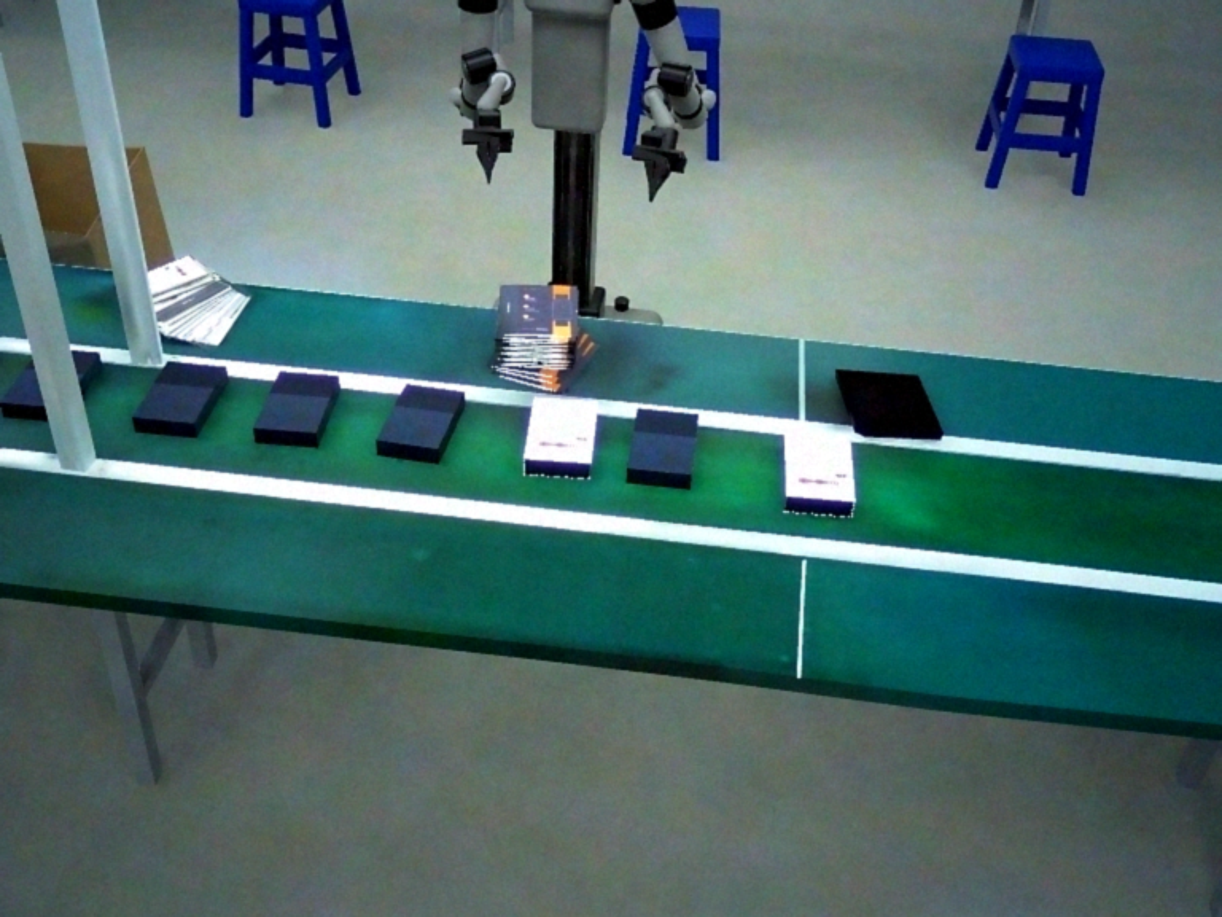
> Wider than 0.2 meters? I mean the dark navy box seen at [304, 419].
no
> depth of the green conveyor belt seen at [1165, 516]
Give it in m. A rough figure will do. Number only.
2.3
